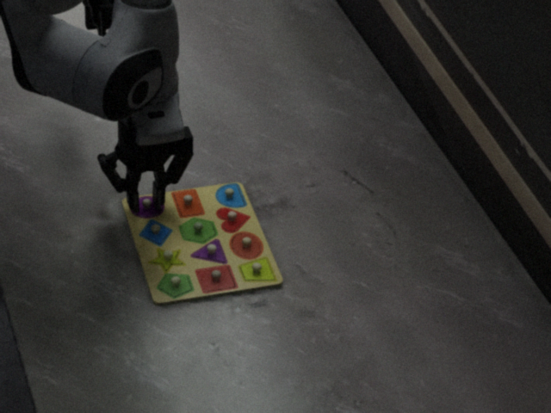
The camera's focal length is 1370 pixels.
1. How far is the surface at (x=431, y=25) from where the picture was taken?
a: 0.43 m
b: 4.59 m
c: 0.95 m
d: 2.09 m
d
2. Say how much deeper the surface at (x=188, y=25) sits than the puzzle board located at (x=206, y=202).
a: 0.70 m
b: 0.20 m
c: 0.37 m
c
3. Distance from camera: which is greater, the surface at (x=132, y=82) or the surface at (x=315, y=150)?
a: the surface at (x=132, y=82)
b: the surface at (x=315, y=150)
b
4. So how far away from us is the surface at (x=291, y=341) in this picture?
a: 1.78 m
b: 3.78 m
a
